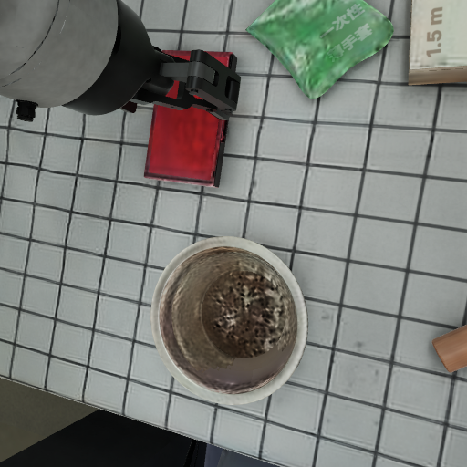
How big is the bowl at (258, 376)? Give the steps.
Real size ~ 13.4 cm
Edge pixels: (229, 236), (229, 404)
Size in pixels = 404 - 236 = 168 px
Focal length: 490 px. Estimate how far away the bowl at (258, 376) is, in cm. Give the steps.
Depth = focal length * real size / size in pixels = 490 * 13.4 / 168 = 39.1 cm
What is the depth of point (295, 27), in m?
0.416
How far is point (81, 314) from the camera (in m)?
0.498
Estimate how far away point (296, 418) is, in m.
0.422
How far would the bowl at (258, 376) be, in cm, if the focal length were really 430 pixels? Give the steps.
Depth = focal length * real size / size in pixels = 430 * 13.4 / 168 = 34.3 cm
